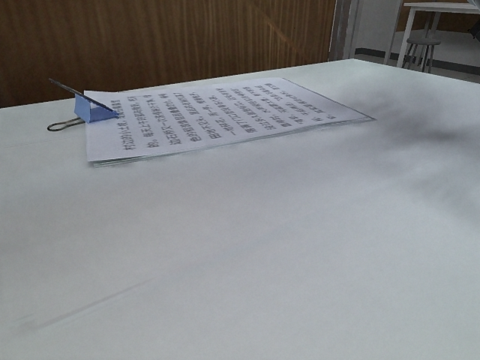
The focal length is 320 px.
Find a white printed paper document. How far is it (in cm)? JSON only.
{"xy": [128, 141], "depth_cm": 30.3}
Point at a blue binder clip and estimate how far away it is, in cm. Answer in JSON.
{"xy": [85, 106], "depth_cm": 34.3}
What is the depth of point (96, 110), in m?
0.374
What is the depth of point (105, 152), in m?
0.280
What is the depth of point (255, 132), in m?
0.331
